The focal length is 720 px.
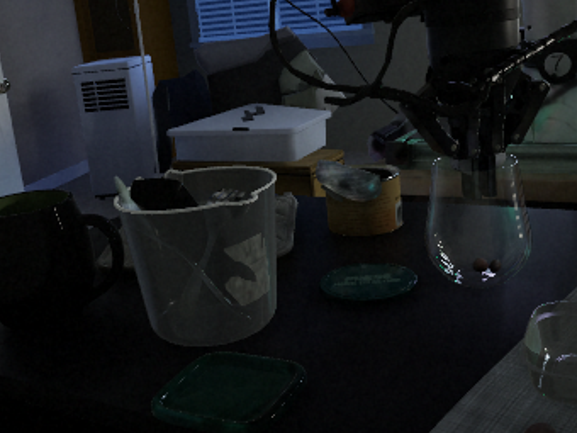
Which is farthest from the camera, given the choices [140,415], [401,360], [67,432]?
[67,432]

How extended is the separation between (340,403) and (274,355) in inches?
3.37

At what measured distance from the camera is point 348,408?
47.3cm

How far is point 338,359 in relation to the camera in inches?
21.08

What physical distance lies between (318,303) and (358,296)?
0.037 metres

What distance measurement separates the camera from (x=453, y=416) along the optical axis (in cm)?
44.8

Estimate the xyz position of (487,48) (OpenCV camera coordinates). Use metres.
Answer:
(0.156, -0.131, 0.555)

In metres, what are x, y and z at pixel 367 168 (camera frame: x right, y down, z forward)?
(0.093, -0.057, 0.844)

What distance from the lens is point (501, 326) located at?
1.830 feet

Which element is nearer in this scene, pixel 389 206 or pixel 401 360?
pixel 401 360

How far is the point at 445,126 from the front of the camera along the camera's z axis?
118.8 centimetres

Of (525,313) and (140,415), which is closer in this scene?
(140,415)

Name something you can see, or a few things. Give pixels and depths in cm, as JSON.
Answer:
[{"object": "clear measuring cup", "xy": [207, 260], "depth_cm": 53.3}, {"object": "clear stemless glass", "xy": [479, 250], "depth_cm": 59.3}, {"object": "open can", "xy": [352, 209], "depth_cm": 77.8}]

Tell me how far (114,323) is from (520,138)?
38.6cm

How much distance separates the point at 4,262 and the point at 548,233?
1.715 feet

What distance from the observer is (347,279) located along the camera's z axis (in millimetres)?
660

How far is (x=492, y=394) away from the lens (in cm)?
46.7

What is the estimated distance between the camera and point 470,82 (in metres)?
0.580
